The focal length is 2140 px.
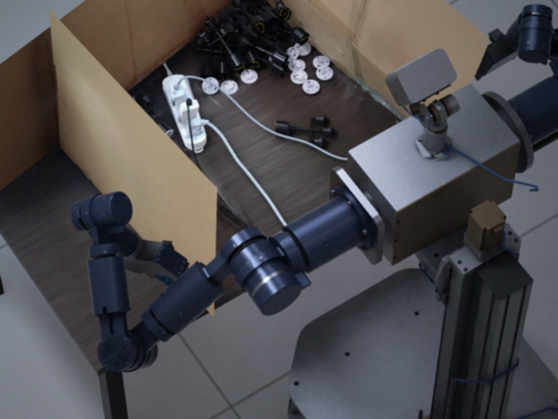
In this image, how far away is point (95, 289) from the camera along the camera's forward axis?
13.480 ft

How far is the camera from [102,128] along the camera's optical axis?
4.521m

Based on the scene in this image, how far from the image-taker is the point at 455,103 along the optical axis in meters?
4.015

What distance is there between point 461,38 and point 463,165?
447 mm

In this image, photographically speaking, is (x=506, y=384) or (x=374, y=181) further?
(x=506, y=384)

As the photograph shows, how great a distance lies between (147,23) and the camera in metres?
4.760

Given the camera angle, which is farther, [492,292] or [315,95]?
[315,95]

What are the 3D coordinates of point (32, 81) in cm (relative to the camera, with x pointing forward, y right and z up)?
(456.0, -52.5, 27.1)

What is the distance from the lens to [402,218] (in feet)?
13.379

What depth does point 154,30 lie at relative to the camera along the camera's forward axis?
189.02 inches

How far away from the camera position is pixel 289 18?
490.2 centimetres

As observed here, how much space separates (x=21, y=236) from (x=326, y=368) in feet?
2.525

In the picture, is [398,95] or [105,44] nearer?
[398,95]

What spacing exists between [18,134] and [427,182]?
1030 mm

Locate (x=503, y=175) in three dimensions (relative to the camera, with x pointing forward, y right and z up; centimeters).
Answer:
(420.0, 44.1, 6.6)

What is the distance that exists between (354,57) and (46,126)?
0.704 meters

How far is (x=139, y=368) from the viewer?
4.170m
